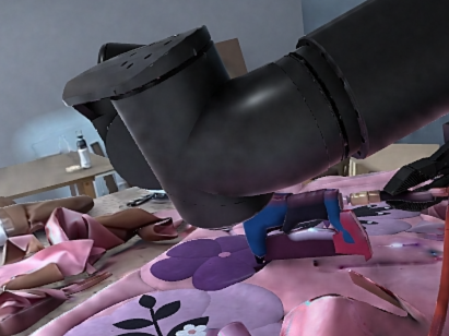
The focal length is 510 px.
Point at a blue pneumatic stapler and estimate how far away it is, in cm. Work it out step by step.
Pixel: (300, 207)
Endpoints: (338, 191), (340, 255)
Size in the image = √((340 − 338)² + (255 − 191)²) = 64 px
Actual size ≈ 10.6 cm
Depth = focal length × actual size / size in the image = 510 × 10.6 / 64 = 84.5 cm
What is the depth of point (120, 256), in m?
1.35
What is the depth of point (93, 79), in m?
0.35
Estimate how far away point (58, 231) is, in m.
1.33
